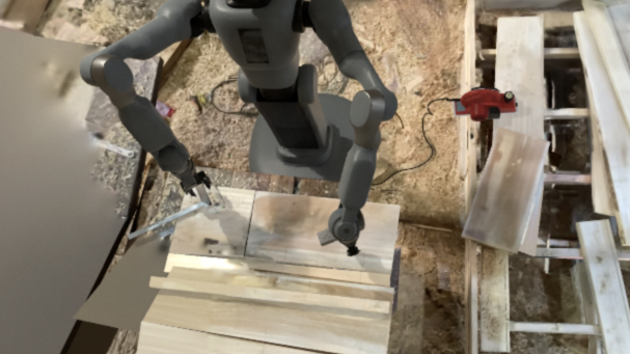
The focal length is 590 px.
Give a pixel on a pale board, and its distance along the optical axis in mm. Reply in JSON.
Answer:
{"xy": [595, 241], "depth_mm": 2387}

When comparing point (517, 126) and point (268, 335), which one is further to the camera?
point (517, 126)

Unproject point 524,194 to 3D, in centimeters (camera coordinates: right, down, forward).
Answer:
(85.8, 7.2, 242.5)

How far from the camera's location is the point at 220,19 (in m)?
1.742

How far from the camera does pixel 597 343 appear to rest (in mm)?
2330

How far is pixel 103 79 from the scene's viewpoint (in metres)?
1.579

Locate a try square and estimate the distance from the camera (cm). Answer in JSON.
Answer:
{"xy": [201, 192], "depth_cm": 214.8}

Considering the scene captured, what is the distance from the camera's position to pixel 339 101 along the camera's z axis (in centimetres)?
282.7

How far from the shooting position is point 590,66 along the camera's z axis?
102.91 inches

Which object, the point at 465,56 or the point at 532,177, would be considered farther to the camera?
the point at 465,56

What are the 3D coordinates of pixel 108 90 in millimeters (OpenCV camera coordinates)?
(-560, -234, 1612)

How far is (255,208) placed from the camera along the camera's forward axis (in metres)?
2.116

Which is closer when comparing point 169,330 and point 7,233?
point 169,330

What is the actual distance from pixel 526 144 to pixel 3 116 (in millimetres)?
2198

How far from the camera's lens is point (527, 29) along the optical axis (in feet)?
8.923

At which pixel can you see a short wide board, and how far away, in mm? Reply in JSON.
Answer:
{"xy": [513, 193], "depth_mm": 2437}

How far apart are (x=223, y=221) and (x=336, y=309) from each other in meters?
0.515

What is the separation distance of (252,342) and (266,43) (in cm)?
95.8

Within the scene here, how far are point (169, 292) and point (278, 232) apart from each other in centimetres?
42.5

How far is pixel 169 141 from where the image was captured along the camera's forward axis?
1.807m
